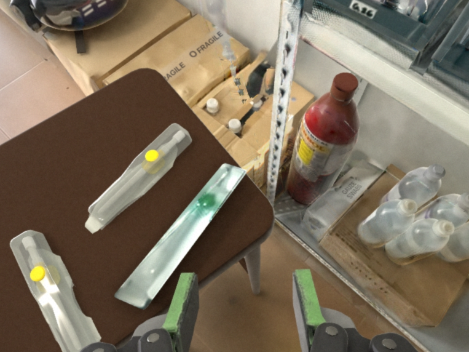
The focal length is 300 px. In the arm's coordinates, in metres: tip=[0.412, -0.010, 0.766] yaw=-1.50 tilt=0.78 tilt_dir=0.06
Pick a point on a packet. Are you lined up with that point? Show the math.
Packet: pixel (197, 221)
Where the gripper would land, going straight down: (254, 317)
Gap right in the picture ≈ -0.040 m
Gap up in the picture ≈ 0.062 m
Picture right, in the arm's axes = (cos(yaw), sin(yaw)) = (cos(-1.50), sin(-1.50)) = (0.071, -0.997)
Picture up, in the arm's axes = (-sin(yaw), cos(yaw)) = (0.997, 0.071)
Move = gap right * picture right + gap up * picture up = -0.040 * (0.071, -0.997) + 0.062 * (0.997, 0.071) = (0.059, 0.044) m
Goal = tip + move = (0.412, -0.010) + (0.059, 0.044) = (0.471, 0.034) m
Length of the move = sqrt(0.059^2 + 0.044^2) = 0.074 m
Lined up (within 0.02 m)? 0.074 >= 0.02, so no
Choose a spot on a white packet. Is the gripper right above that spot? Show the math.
White packet: pixel (55, 310)
Where the gripper would land, going straight down: (254, 317)
Gap right in the picture ≈ -0.153 m
Gap up in the picture ≈ -0.004 m
Picture right, in the arm's axes = (cos(yaw), sin(yaw)) = (cos(-1.50), sin(-1.50)) = (0.071, -0.997)
Picture up, in the arm's axes = (-sin(yaw), cos(yaw)) = (0.997, 0.071)
Move = gap right * picture right + gap up * picture up = -0.153 * (0.071, -0.997) + (-0.004) * (0.997, 0.071) = (-0.015, 0.152) m
Goal = tip + move = (0.412, -0.010) + (-0.015, 0.152) = (0.397, 0.142) m
Length of the move = sqrt((-0.015)^2 + 0.152^2) = 0.153 m
Lined up (within 0.02 m)? 0.153 >= 0.02, so no
